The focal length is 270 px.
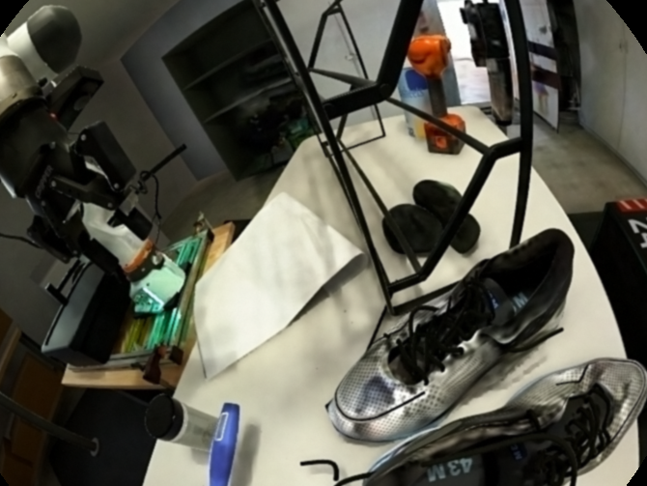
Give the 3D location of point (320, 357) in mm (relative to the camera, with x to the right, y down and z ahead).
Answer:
(-4, 137, 297)

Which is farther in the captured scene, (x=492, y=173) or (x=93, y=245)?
(x=492, y=173)

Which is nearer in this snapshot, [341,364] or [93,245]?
[93,245]

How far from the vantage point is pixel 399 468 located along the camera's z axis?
112 mm

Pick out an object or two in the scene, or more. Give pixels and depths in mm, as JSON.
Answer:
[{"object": "black stand", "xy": [398, 50], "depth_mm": 134}, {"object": "white paper", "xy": [278, 237], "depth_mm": 462}, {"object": "orange cordless drill", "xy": [430, 51], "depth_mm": 369}, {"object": "shoe", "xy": [478, 470], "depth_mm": 131}]

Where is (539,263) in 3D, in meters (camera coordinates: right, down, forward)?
(0.232, 0.019, 0.219)

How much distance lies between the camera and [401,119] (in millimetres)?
744

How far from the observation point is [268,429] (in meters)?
0.246

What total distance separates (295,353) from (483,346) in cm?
22.5

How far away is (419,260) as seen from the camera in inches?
13.73

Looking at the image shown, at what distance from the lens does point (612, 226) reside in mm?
575

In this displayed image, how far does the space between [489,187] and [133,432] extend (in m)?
2.218

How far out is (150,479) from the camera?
0.692 feet

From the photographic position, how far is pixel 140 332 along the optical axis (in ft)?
2.147

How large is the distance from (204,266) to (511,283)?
0.817 m

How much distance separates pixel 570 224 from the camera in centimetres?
27.8

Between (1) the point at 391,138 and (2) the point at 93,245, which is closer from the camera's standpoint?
(2) the point at 93,245

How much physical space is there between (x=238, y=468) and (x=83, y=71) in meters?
0.453
